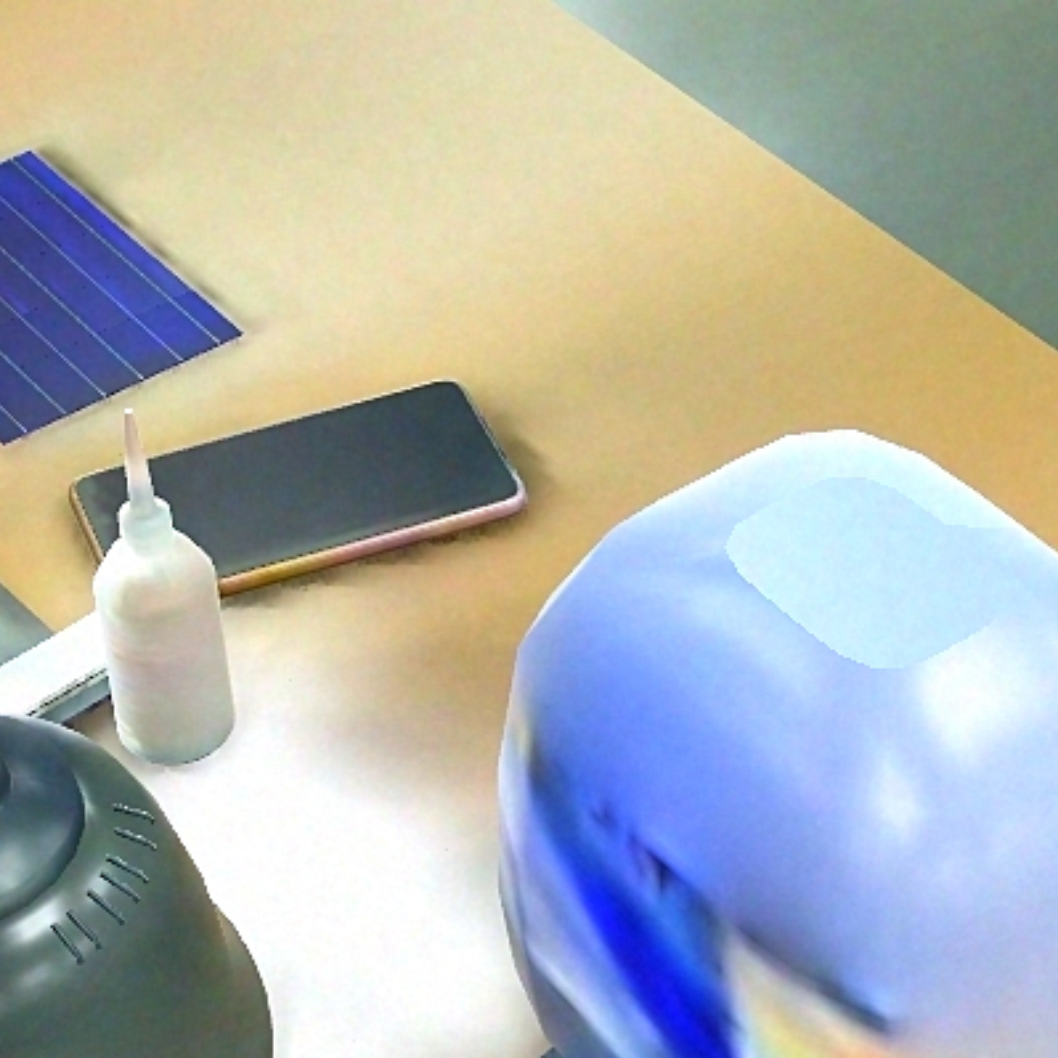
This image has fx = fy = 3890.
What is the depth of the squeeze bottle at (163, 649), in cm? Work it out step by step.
Real size: about 4.2 cm
Endpoints: (106, 658), (225, 640)
Size in the image = sqrt((225 - 106)^2 + (658 - 640)^2) = 120 px
Distance = focal length * real size / size in the image = 3890 * 4.2 / 120 = 136.2 cm
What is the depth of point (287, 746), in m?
1.39
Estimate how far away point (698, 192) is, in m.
1.65
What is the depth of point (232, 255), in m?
1.62
